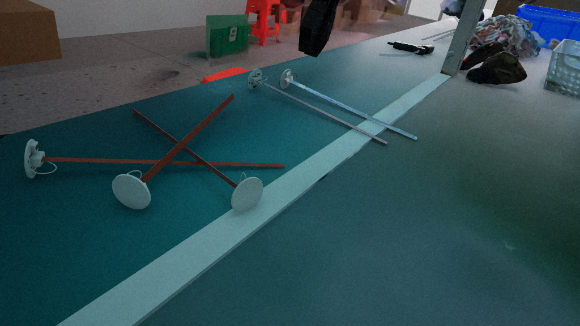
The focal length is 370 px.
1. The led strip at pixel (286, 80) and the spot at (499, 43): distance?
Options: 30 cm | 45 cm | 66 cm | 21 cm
66 cm
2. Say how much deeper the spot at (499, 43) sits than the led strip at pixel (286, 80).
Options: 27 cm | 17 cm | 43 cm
27 cm
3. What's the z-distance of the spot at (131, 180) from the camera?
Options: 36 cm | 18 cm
36 cm
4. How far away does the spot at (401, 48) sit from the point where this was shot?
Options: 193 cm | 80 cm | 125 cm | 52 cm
125 cm
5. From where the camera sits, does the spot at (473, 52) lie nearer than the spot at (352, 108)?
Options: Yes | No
No
